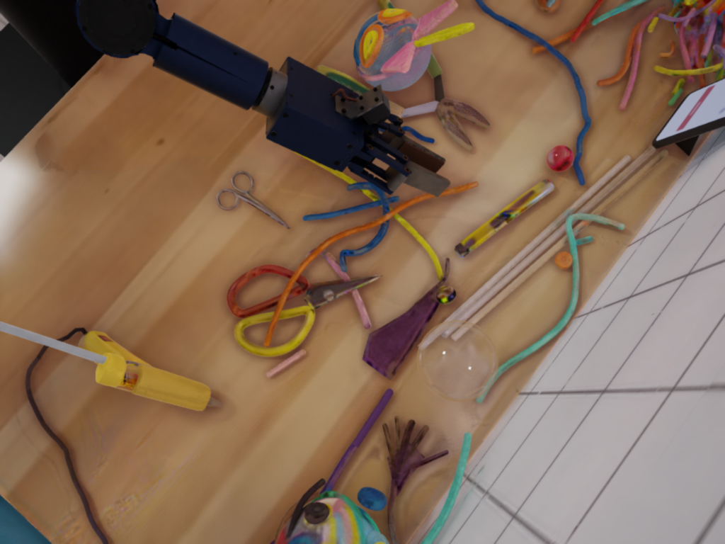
- viewer distance to the spot at x=405, y=321 (mm): 684
- the large scissors at x=321, y=291 distance from lens (mm): 691
- measured depth of the spot at x=675, y=132 (mm): 685
- the yellow hot glue gun at x=131, y=373 z-depth (mm): 616
- depth reading for the spot at x=408, y=426 (mm): 661
